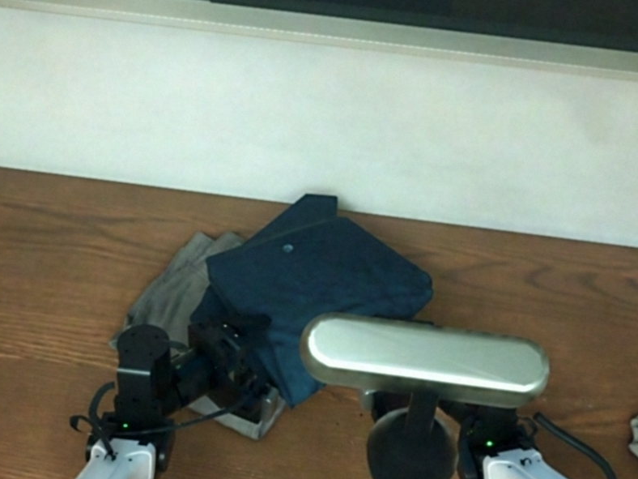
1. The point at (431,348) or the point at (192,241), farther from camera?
point at (192,241)
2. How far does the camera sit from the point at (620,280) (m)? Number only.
1.40
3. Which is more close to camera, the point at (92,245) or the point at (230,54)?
point at (230,54)
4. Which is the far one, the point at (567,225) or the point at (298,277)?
point at (567,225)
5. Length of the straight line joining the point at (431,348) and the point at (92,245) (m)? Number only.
1.19
